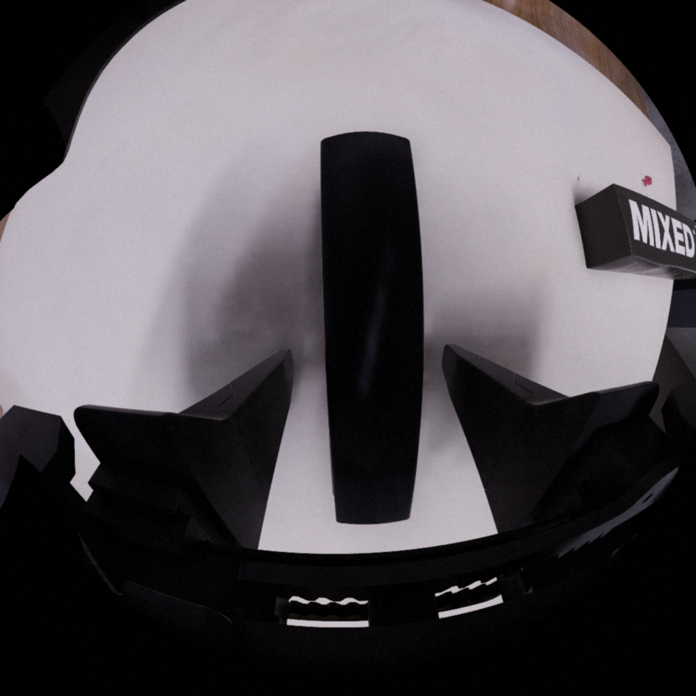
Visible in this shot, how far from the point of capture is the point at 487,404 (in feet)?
0.26

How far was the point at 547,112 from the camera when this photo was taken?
0.394 feet

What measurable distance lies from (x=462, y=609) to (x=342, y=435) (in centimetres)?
20.2

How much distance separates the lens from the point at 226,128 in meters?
0.13

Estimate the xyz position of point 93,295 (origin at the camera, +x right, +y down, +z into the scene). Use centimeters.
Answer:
(-16.5, -3.4, 13.5)

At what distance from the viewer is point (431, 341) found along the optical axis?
131mm

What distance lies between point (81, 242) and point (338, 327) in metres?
0.20

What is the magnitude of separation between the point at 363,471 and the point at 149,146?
0.23m

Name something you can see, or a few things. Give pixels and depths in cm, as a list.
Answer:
- black box (618,234): 9.3 cm
- black stapler (370,237): 7.8 cm

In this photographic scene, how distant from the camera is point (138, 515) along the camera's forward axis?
40 mm

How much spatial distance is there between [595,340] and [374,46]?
24.4 cm

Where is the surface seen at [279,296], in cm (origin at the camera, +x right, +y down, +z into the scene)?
(-3.3, -2.5, 13.3)

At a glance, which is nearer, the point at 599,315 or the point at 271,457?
the point at 271,457

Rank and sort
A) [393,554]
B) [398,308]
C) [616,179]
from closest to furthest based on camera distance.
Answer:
[393,554]
[398,308]
[616,179]

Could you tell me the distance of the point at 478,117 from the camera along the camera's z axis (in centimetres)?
12.3

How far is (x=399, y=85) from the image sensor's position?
0.408 feet

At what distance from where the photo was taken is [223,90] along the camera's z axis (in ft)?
0.41

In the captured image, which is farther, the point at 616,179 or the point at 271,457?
the point at 616,179
